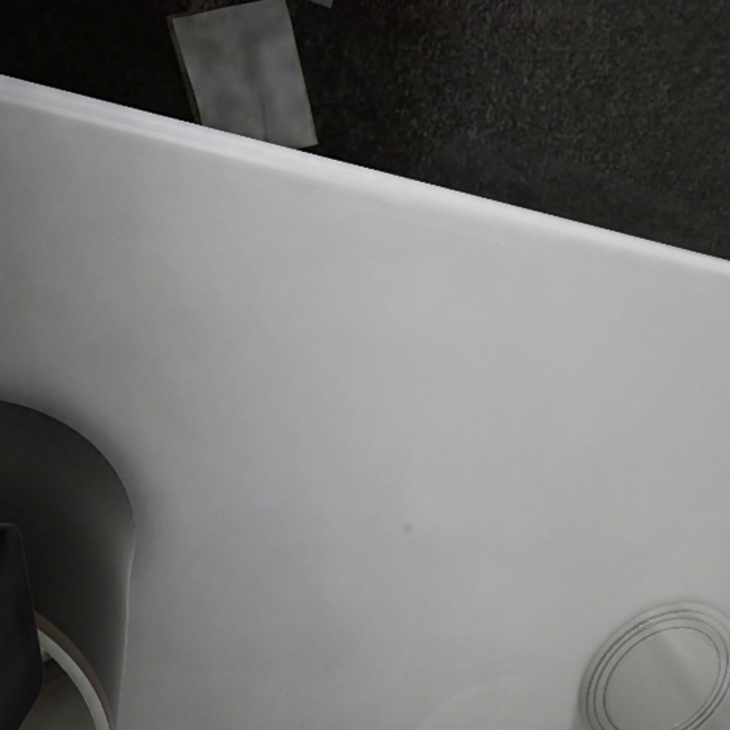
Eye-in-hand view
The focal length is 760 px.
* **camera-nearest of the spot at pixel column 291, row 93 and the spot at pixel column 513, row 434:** spot at pixel column 513, row 434
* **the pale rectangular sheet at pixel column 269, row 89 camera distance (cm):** 103.2
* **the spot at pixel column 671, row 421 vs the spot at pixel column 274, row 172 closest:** spot at pixel column 274, row 172
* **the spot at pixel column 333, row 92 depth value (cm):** 106.4
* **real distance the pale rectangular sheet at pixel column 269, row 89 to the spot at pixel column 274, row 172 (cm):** 88.8
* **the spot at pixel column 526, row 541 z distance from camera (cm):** 26.8
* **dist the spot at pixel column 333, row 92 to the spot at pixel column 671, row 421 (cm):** 90.7
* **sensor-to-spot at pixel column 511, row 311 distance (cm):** 24.0
